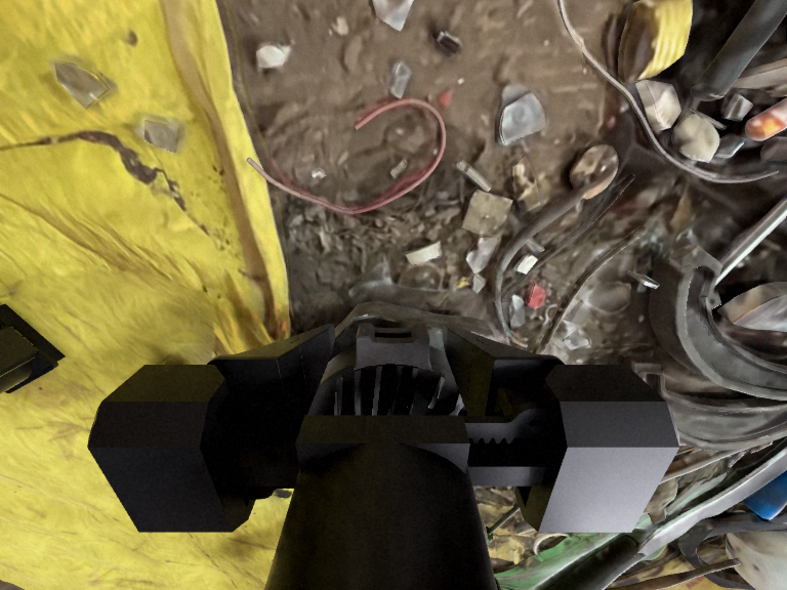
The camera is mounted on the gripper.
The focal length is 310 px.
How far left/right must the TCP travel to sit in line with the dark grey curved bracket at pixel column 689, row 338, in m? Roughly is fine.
0.21 meters right
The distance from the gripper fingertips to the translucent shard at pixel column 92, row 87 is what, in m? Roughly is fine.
0.22 meters
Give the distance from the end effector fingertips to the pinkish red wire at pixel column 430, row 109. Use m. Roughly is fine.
0.14 meters
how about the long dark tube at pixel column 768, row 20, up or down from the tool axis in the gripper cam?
Up
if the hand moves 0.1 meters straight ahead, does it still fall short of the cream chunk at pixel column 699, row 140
No
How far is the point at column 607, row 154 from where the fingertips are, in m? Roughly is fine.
0.18 meters
